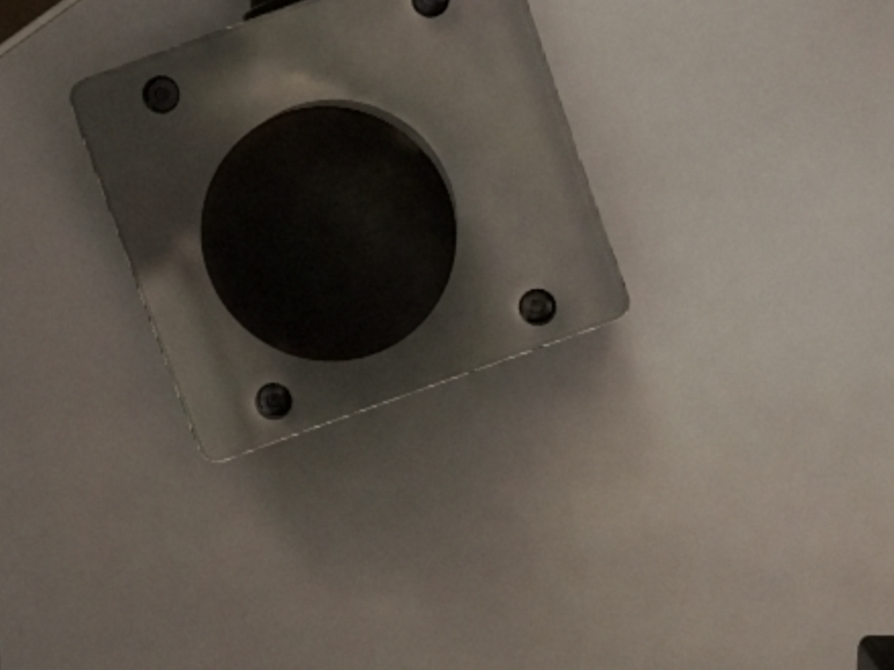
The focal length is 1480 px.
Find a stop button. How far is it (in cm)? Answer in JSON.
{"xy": [365, 273], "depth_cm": 20.9}
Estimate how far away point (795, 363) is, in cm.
31.7
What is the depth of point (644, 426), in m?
0.316
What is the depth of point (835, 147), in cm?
31.5
